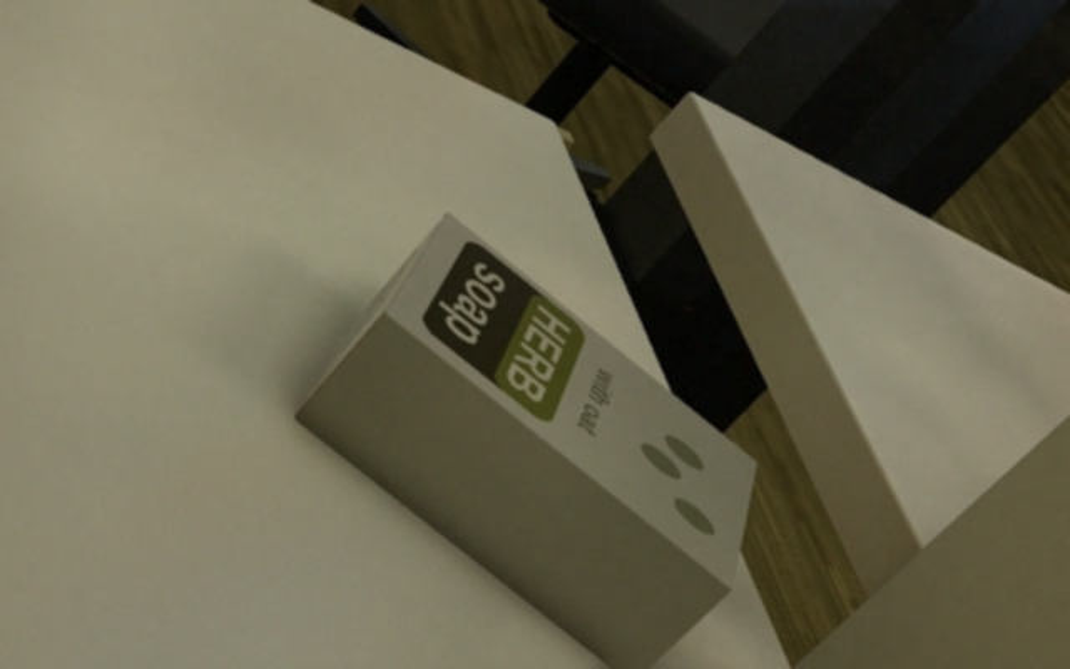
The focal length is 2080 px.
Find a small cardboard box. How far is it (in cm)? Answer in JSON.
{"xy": [559, 499], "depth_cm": 53.9}
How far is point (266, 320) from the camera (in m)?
0.571
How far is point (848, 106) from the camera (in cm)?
120.5
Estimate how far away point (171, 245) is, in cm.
56.7
